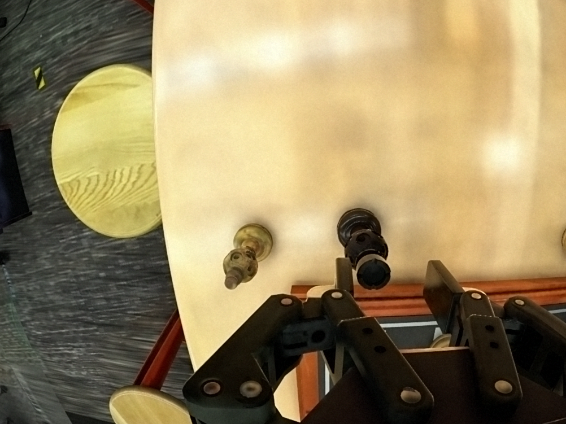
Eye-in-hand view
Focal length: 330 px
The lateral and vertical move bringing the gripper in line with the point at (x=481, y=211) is 84 millimetres right and 17 millimetres up.
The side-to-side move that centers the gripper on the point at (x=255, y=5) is 79 millimetres left.
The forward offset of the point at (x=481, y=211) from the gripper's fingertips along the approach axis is 70 millimetres.
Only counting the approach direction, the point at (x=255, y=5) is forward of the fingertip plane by 68 millimetres.
